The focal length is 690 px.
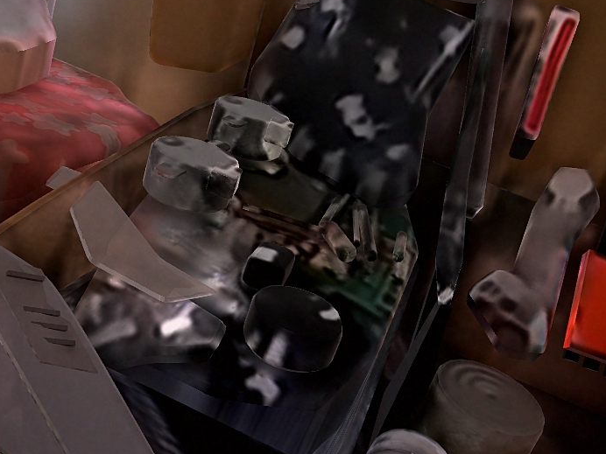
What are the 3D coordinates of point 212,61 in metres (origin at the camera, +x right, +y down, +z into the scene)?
(-0.038, -0.069, 0.285)

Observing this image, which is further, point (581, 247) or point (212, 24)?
point (581, 247)

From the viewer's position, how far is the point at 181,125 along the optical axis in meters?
0.263

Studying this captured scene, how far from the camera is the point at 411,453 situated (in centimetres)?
21.2

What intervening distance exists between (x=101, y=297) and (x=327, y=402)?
0.069m

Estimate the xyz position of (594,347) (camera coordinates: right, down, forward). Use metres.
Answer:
(0.105, 0.044, 0.248)

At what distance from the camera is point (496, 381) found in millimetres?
262

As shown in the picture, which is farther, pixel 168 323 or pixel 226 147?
pixel 226 147

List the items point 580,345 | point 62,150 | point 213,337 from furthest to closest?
point 580,345
point 62,150
point 213,337

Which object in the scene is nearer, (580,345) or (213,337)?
(213,337)

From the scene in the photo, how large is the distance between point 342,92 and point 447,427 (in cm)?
12.6

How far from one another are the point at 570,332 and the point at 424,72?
0.110 metres

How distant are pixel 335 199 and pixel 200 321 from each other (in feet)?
0.255

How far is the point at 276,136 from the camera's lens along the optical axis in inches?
9.05

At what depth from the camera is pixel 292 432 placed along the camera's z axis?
19.1 cm

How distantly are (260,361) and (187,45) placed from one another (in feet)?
0.479

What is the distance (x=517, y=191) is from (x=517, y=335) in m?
0.068

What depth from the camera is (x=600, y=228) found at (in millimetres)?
294

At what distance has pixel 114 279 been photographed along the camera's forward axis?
0.627ft

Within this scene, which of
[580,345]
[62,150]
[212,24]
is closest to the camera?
[62,150]

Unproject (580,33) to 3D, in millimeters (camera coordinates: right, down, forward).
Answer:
(109, -76, 269)

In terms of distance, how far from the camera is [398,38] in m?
0.255

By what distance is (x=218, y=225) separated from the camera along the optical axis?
0.703ft
